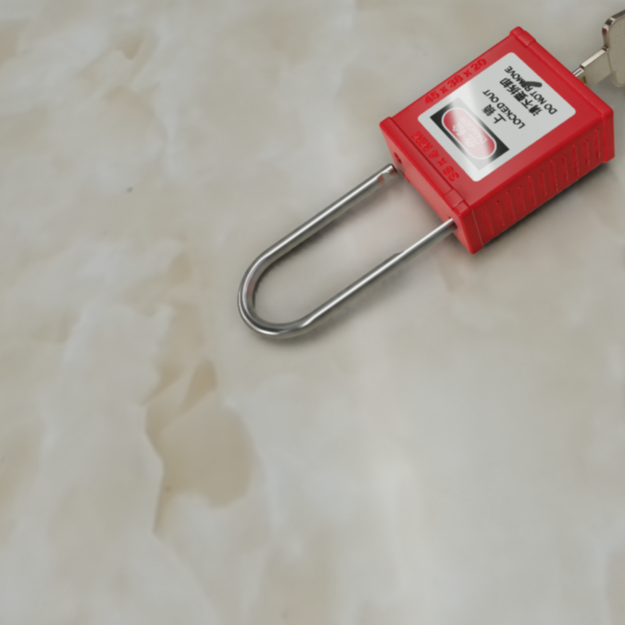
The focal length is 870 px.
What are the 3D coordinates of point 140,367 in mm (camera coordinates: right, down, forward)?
(-46, 15, 234)

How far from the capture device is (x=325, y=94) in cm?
26.6

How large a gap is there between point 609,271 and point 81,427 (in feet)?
0.462

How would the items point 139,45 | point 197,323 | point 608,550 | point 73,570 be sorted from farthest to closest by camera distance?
point 139,45 → point 197,323 → point 73,570 → point 608,550

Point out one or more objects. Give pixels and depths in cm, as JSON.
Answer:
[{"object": "red padlock", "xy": [520, 158], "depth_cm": 21.2}]

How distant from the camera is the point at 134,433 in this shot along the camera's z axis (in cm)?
22.5

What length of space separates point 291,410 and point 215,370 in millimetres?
25

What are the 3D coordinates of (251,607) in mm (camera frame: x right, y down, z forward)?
(-14, 66, 197)

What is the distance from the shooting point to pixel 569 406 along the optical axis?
0.665ft

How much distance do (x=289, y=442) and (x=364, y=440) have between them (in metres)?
0.019

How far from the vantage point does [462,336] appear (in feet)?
0.713

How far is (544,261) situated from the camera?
22.2 centimetres

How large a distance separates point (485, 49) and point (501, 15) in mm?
14

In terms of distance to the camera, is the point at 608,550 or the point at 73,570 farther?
the point at 73,570

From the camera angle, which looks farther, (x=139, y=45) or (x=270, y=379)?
(x=139, y=45)

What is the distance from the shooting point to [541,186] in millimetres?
219

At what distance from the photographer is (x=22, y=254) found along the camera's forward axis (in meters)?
0.262

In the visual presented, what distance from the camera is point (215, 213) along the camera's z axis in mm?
254
